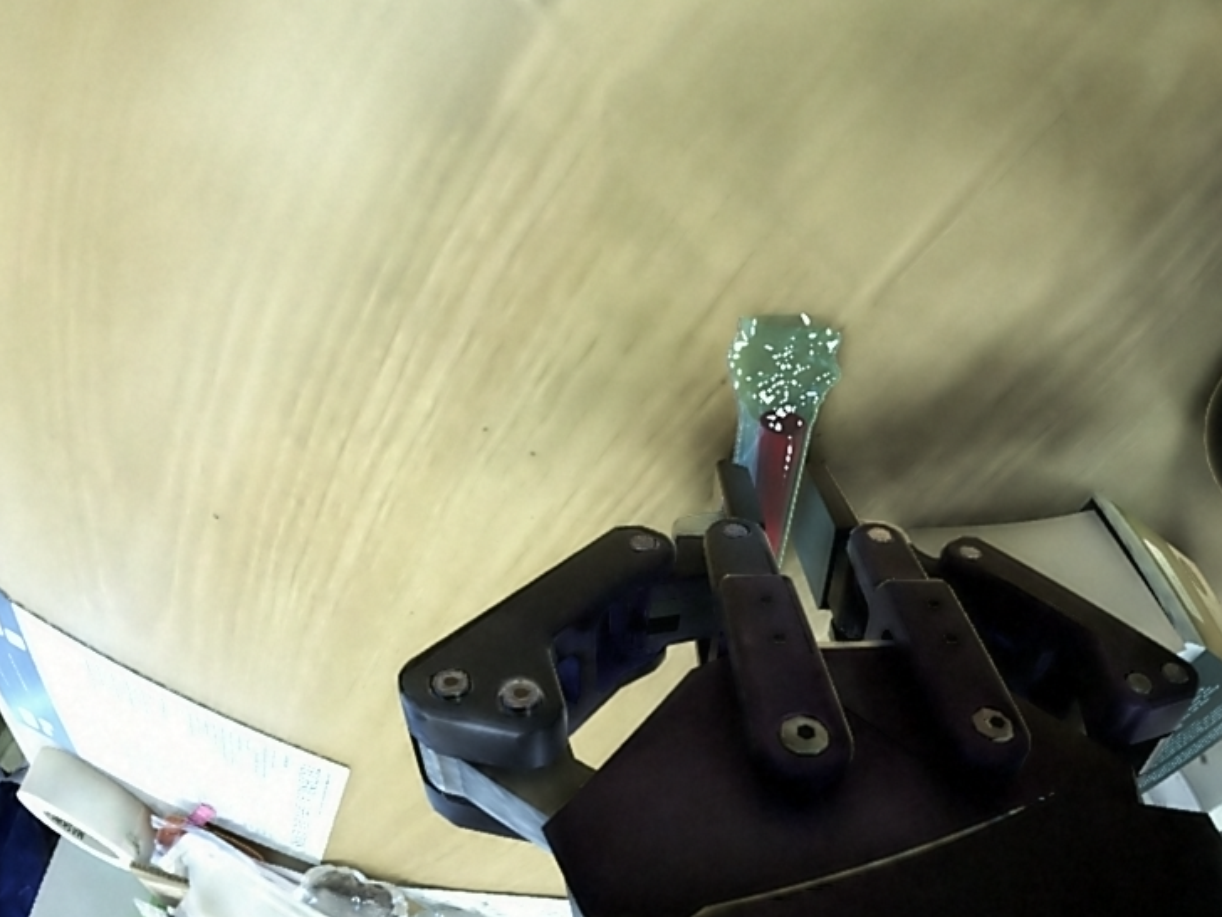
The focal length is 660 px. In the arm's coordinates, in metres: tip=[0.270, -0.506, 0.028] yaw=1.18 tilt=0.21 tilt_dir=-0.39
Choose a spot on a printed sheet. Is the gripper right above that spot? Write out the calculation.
Printed sheet: at (267, 786)
Spot straight below the gripper: (766, 486)
Offset right in the picture ≈ -0.245 m
Offset up in the picture ≈ -0.234 m
Picture right, in the arm's axes = (cos(yaw), sin(yaw)) = (cos(1.18), sin(1.18)) = (0.381, 0.925)
Picture up, in the arm's axes = (-sin(yaw), cos(yaw)) = (-0.925, 0.381)
Move = offset right × picture right + offset up × picture up = -0.245 × (0.381, 0.925) + (-0.234) × (-0.925, 0.381) = (0.123, -0.316) m
New position = tip + move = (0.270, -0.506) + (0.123, -0.316) = (0.393, -0.822) m
Length of the move = √(0.123² + (-0.316)²) = 0.339 m
Lined up (within 0.02 m)? 0.339 ≥ 0.02, so no
